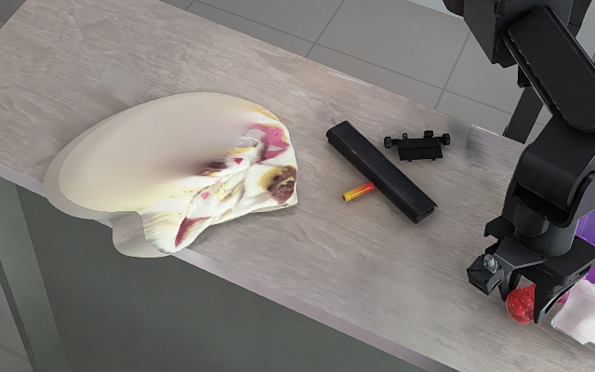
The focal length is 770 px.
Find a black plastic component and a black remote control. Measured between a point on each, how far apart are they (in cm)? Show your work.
Black plastic component: at (418, 150), depth ~ 99.8 cm
Black remote control: at (345, 155), depth ~ 97.8 cm
Gap across the image ~ 9.7 cm
Depth gap = 99.8 - 97.8 = 2.0 cm
Total distance = sqrt(gap across the image**2 + depth gap**2) = sqrt(9.7**2 + 2.0**2) = 9.9 cm
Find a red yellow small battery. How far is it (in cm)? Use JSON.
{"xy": [344, 195], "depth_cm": 93.3}
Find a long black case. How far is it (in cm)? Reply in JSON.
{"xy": [401, 190], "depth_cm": 93.4}
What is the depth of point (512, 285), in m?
0.848
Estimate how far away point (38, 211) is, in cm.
122.3
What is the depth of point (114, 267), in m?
1.242
